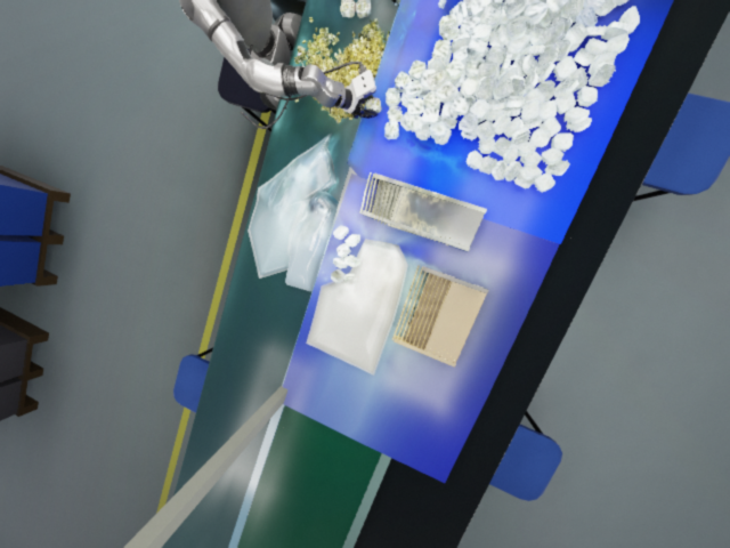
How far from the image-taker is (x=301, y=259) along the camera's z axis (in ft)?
2.788

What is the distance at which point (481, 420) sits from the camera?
841mm

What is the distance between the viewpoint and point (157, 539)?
0.462 m

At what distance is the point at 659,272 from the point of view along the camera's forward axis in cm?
131.1

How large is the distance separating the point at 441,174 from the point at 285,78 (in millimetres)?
502

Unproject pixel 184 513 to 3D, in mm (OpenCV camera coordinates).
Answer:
(-387, 512, 521)

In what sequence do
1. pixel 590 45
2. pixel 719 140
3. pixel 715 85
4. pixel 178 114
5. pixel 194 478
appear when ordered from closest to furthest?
pixel 194 478 < pixel 590 45 < pixel 719 140 < pixel 715 85 < pixel 178 114

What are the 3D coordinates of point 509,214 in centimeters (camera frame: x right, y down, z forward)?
(43.9, -18.2, 73.9)

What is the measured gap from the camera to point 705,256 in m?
1.268

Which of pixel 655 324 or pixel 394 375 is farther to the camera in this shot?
pixel 655 324

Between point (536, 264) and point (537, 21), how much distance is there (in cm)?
64.2

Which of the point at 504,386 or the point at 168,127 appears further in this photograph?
the point at 168,127

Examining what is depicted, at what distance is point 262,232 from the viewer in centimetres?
91.9

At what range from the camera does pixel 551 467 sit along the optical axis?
1.049 metres

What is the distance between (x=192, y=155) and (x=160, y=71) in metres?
0.649

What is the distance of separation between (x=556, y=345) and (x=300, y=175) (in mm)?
1025

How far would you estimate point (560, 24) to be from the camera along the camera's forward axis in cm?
63.7

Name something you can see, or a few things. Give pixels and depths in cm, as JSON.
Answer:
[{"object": "white bag", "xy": [375, 291], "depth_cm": 79.6}, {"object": "clear plastic bag", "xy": [268, 232], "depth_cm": 91.2}, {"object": "silver-grey slatted tray", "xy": [443, 228], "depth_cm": 74.6}]
